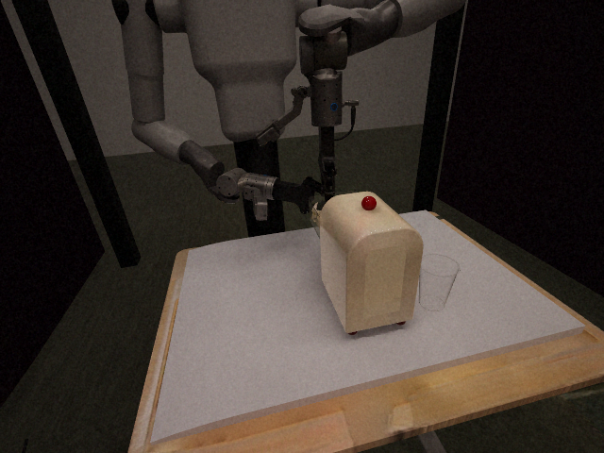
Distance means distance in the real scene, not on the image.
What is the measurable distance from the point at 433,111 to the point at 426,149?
0.822 ft

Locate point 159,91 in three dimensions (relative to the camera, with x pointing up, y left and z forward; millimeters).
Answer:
(361, 381, 821)

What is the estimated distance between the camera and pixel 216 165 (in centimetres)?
80.1

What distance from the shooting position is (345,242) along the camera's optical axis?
1.532 ft

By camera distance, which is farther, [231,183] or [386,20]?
[231,183]

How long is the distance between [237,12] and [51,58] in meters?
1.310

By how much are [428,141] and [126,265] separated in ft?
7.075

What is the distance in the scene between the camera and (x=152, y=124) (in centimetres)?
85.0

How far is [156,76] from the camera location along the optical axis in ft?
2.609

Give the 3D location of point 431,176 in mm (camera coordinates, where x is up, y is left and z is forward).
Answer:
(359, -923, 2191)

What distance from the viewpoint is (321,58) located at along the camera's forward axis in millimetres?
504

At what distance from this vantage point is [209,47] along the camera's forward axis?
71.1cm

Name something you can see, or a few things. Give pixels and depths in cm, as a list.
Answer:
- clear plastic cup (432, 291): 56.3 cm
- cream drawer cabinet (360, 280): 47.8 cm

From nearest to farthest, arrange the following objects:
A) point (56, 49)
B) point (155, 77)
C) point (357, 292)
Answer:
1. point (357, 292)
2. point (155, 77)
3. point (56, 49)

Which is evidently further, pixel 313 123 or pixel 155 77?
pixel 155 77

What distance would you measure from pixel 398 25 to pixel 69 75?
1672 millimetres

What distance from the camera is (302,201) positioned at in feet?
2.466

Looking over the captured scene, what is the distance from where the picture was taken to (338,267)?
0.509 m
